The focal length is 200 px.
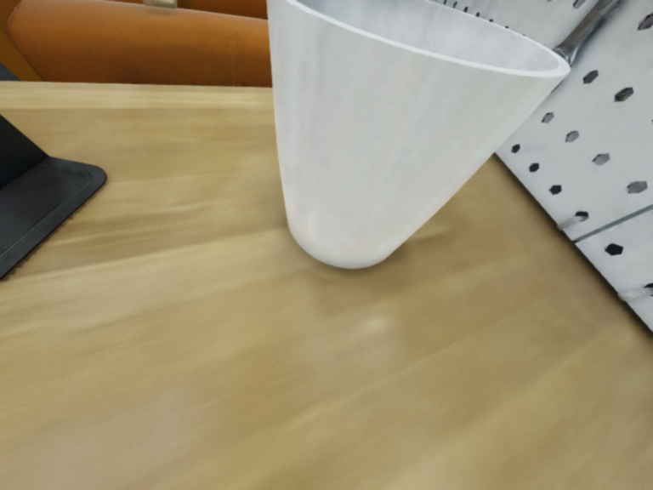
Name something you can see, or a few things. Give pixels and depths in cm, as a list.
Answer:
- white cup (380, 144): 4.4 cm
- wrench (569, 47): 13.6 cm

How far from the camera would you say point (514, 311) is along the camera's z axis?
0.348 feet

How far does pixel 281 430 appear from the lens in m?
0.068

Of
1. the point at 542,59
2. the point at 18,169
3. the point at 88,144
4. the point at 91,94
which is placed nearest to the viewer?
the point at 542,59

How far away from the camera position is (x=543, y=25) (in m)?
0.155

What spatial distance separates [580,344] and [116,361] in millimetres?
207

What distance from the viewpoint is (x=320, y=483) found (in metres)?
0.063

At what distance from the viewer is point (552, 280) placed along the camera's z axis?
12.2cm

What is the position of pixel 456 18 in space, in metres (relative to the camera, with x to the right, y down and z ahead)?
(0.047, -0.081, 0.072)

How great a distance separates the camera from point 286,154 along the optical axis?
0.211ft

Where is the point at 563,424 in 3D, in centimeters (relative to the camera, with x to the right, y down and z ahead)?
(9.7, 7.3, 8.1)

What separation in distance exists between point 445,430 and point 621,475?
2.75 inches

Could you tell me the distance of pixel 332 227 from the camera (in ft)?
0.244

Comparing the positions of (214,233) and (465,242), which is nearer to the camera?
(214,233)

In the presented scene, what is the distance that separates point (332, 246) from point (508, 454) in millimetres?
101

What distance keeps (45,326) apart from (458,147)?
0.476 ft

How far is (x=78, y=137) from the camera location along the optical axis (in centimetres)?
12.5

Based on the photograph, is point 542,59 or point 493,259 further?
point 493,259
